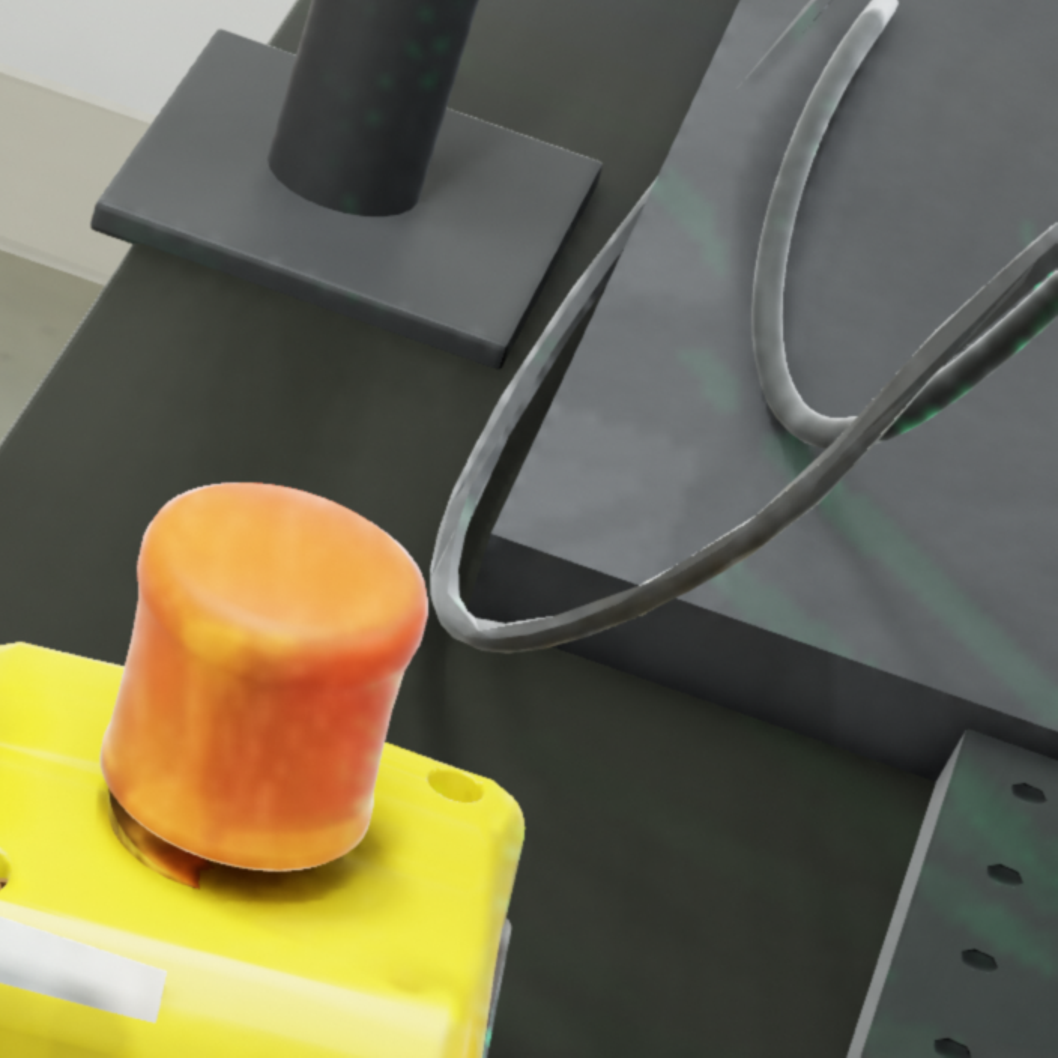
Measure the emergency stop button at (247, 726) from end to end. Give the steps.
Physical span: about 4.9 cm
Edges: (214, 860), (306, 492)
Span in the image = sqrt((306 - 214)^2 + (860 - 492)^2) = 379 px
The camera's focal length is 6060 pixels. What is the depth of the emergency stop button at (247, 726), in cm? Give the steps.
Depth = focal length * physical span / span in the image = 6060 * 4.9 / 379 = 78.3 cm
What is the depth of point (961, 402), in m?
1.030
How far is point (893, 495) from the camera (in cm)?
99.6
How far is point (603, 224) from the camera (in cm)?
108.7
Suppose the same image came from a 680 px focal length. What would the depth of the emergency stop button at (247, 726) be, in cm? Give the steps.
Depth = focal length * physical span / span in the image = 680 * 4.9 / 379 = 8.8 cm
